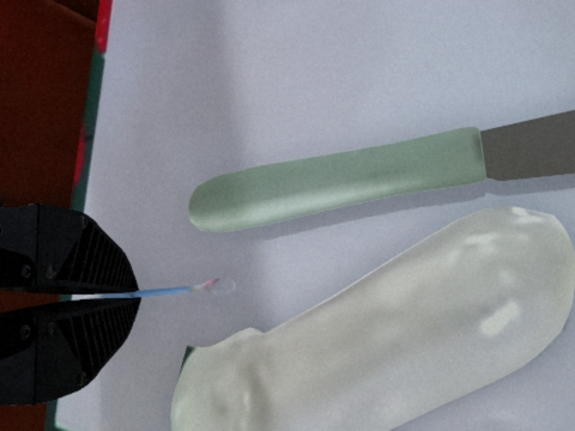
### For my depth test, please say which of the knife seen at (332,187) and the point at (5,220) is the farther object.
The knife seen at (332,187).

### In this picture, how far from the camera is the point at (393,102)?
Around 14.0cm.

